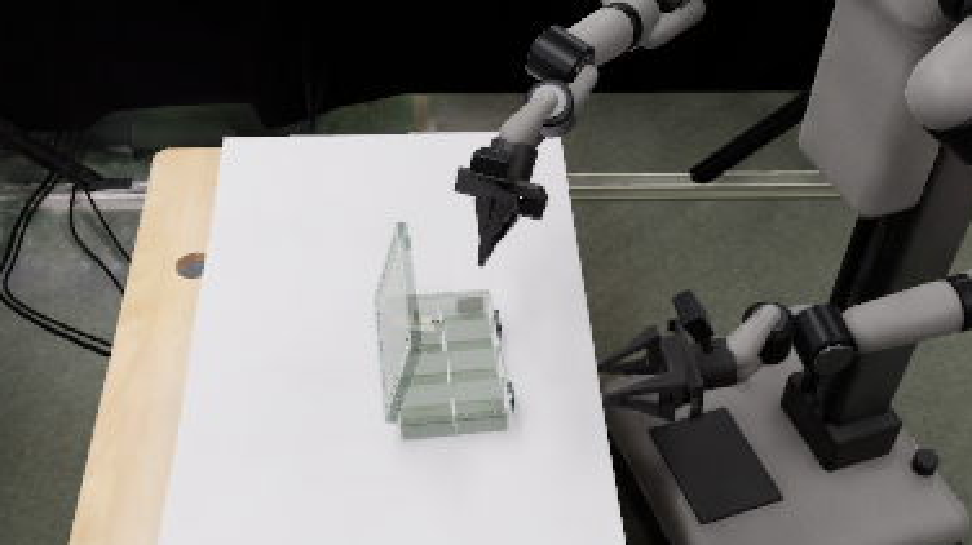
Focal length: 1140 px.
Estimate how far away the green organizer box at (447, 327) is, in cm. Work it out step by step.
Real size ≈ 15.3 cm
Edges: (377, 334), (501, 323)
Size in pixels = √((501 - 377)² + (334 - 323)²) = 124 px
Depth = focal length · real size / size in pixels = 1140 · 15.3 / 124 = 140.7 cm
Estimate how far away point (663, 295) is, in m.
2.445
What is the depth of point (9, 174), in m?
2.692
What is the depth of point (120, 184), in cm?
259.4
